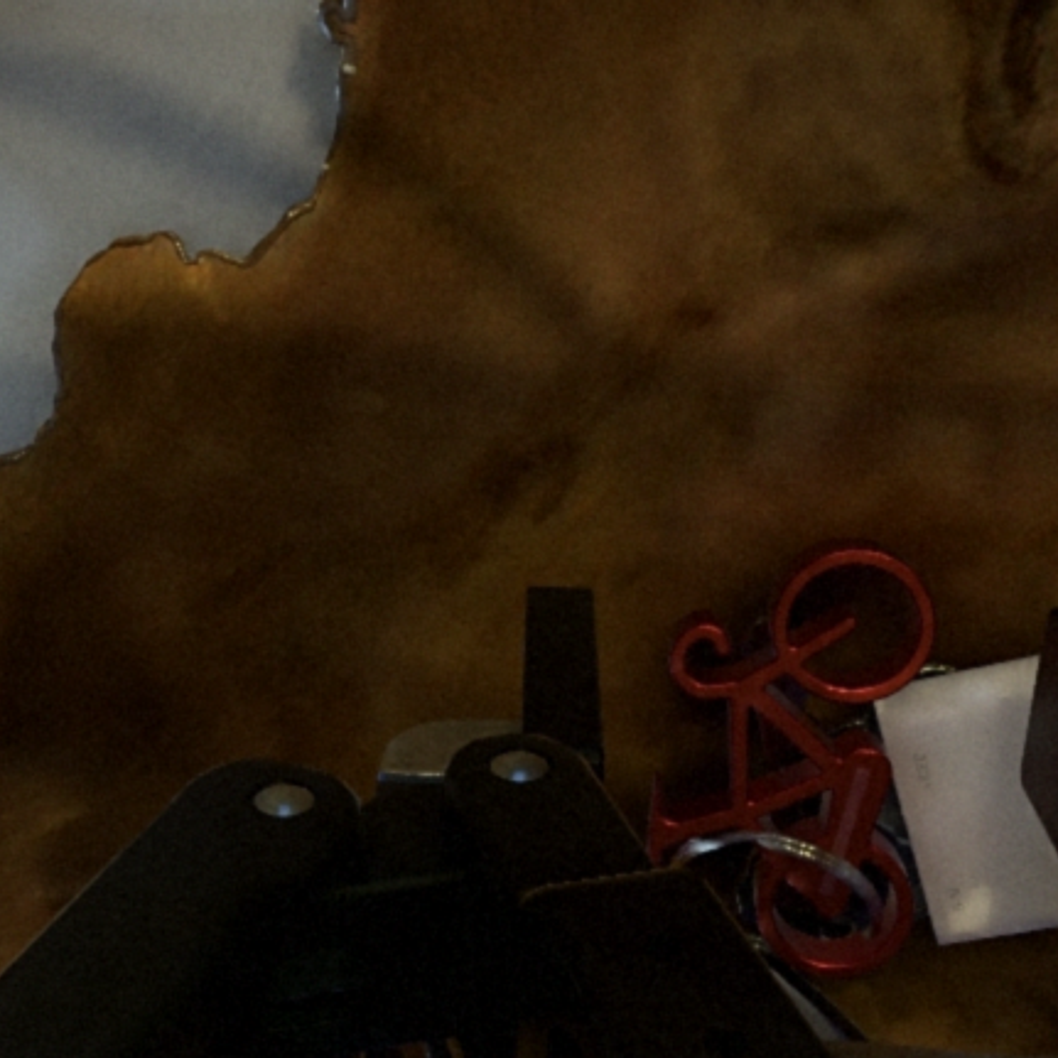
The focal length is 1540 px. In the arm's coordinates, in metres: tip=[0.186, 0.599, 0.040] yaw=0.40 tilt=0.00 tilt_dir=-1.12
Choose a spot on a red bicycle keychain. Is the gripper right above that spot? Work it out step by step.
Red bicycle keychain: at (830, 781)
Where the gripper would land: (768, 560)
Gap right in the picture ~ 0.009 m
Gap up in the picture ~ -0.023 m
Picture right, in the arm's axes = (cos(yaw), sin(yaw)) = (cos(0.40), sin(0.40)) = (0.921, 0.389)
Picture up, in the arm's axes = (-sin(yaw), cos(yaw)) = (-0.389, 0.921)
Move = gap right * picture right + gap up * picture up = 0.009 * (0.921, 0.389) + (-0.023) * (-0.389, 0.921) = (0.017, -0.018) m
New position = tip + move = (0.186, 0.599) + (0.017, -0.018) = (0.203, 0.581) m
Length of the move = sqrt(0.017**2 + (-0.018)**2) = 0.025 m
Lined up (within 0.02 m)? 0.025 >= 0.02, so no
